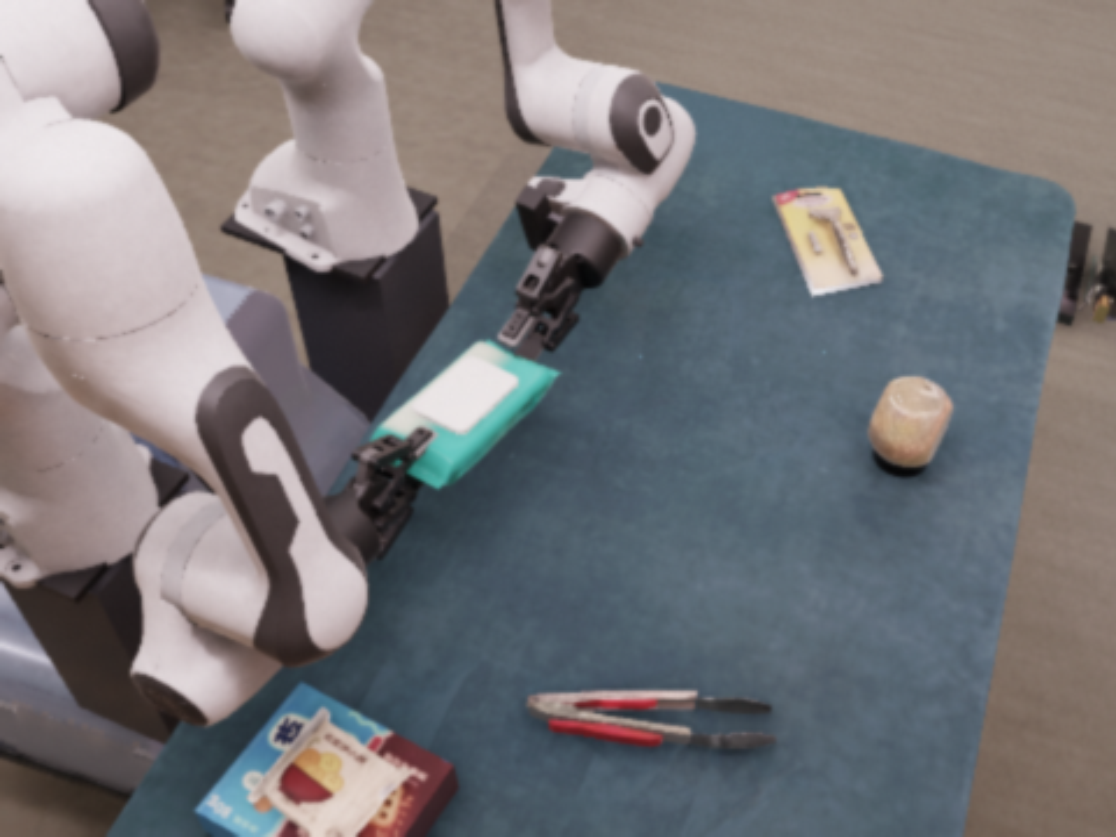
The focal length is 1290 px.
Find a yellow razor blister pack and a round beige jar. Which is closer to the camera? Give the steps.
Yellow razor blister pack: at (826, 254), depth ~ 165.5 cm
Round beige jar: at (903, 408), depth ~ 137.1 cm
Depths: 137.1 < 165.5
Answer: round beige jar
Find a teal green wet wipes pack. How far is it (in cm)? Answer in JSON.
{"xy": [482, 405], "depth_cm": 126.8}
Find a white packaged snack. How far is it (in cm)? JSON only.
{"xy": [342, 803], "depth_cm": 106.5}
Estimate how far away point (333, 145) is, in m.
1.458
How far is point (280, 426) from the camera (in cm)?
88.3
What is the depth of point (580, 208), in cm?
138.2
